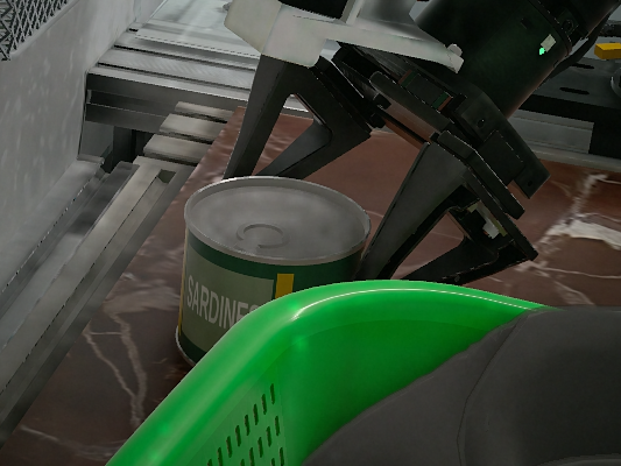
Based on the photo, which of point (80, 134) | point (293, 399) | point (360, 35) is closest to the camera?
point (293, 399)

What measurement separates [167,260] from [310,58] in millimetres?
162

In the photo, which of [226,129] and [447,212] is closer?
[447,212]

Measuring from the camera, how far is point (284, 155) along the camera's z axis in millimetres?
800

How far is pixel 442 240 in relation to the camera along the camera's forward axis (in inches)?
33.80

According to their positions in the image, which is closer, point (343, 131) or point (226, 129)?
point (343, 131)

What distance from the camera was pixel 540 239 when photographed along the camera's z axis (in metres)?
0.870

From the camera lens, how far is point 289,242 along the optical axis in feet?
2.347

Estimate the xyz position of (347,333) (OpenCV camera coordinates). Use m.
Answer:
(0.012, 0.033, 0.590)

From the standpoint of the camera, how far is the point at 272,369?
562 millimetres

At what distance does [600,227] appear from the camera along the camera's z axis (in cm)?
88.9

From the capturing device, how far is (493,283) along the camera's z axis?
824 millimetres

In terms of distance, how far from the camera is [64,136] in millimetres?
977

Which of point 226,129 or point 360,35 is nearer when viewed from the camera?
point 360,35

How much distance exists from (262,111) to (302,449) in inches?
8.64

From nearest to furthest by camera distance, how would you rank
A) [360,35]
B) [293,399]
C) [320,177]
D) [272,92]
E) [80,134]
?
1. [293,399]
2. [360,35]
3. [272,92]
4. [320,177]
5. [80,134]

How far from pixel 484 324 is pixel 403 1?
0.171 m

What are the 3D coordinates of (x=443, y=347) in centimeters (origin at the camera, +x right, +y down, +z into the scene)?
(4.4, 3.8, 59.8)

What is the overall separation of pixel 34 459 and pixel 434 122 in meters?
0.198

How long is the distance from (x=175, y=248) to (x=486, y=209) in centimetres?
17.9

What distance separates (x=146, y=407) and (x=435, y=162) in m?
0.146

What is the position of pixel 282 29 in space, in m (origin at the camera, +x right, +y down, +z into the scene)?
(-0.010, -0.076, 0.673)

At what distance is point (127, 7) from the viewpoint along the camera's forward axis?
105.7cm
